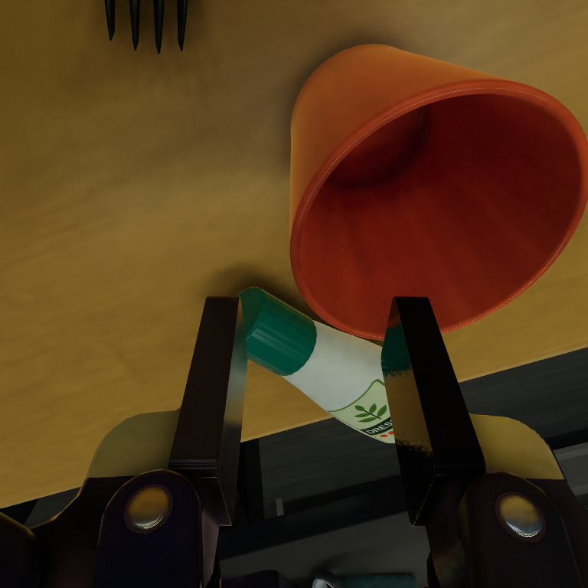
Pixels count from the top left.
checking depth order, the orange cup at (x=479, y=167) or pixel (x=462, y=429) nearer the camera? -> Pixel (x=462, y=429)
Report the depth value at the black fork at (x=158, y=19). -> 5.1 in
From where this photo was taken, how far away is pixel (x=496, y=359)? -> 11.7 in
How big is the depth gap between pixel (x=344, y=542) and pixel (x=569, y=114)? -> 9.1 in
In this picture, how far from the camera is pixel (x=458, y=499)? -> 2.3 in
